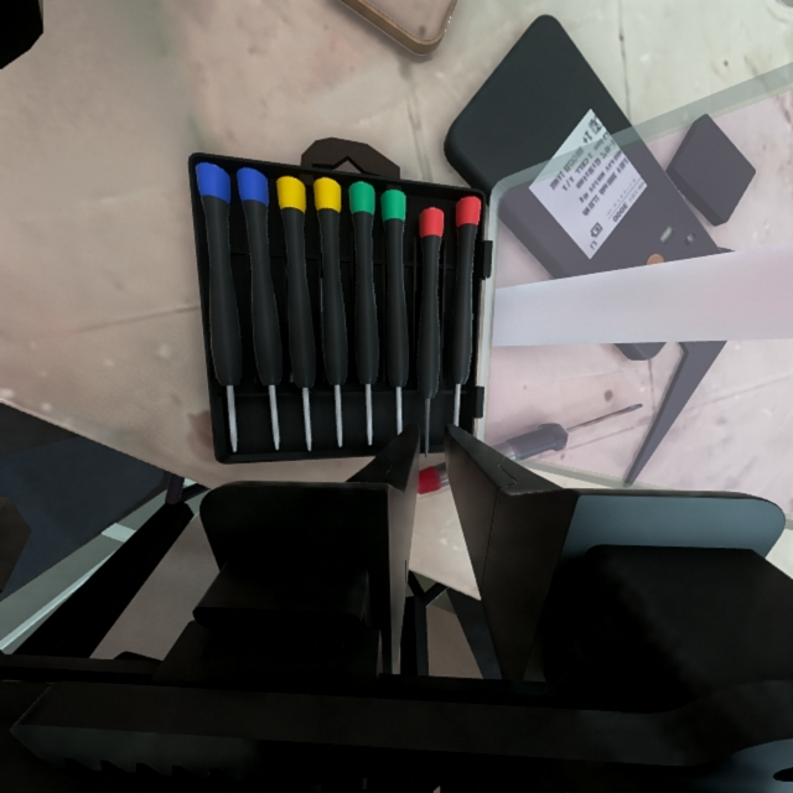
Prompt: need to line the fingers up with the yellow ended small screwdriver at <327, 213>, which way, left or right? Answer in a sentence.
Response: Compared with the jaws, the yellow ended small screwdriver at <327, 213> is off to the left.

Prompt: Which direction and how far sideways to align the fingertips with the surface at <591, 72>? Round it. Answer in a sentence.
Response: The lateral move that lines the hand up with the surface at <591, 72> is 0.07 metres to the right.

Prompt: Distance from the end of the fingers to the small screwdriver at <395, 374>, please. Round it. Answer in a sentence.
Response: The small screwdriver at <395, 374> lies roughly 0.03 metres from the fingertips.

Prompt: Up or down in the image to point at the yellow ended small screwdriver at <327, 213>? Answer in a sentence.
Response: To be aimed dead at the yellow ended small screwdriver at <327, 213>, I should move in my camera view up.

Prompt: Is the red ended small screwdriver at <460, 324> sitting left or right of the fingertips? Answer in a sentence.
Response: Relative to the gripper, the red ended small screwdriver at <460, 324> is on the right.

